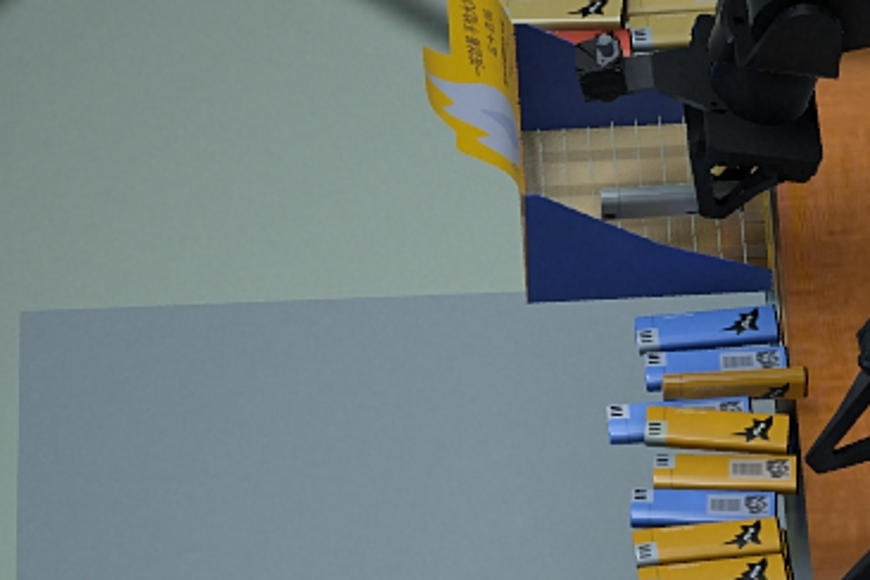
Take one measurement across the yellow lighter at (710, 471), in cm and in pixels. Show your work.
Actual span ≈ 8.0 cm
Opposite edges: (654, 469), (798, 476)
Apparent span = √((798 - 654)² + (476 - 469)²) = 144 px
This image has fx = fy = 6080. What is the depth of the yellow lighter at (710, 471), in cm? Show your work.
Distance from the camera = focal length × actual span / apparent span = 6080 × 8.0 / 144 = 337.8 cm
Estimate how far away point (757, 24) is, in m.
3.276
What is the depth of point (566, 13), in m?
3.558
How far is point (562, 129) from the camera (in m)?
3.523
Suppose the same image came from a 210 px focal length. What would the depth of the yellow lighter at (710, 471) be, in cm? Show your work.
Distance from the camera = focal length × actual span / apparent span = 210 × 8.0 / 144 = 11.7 cm
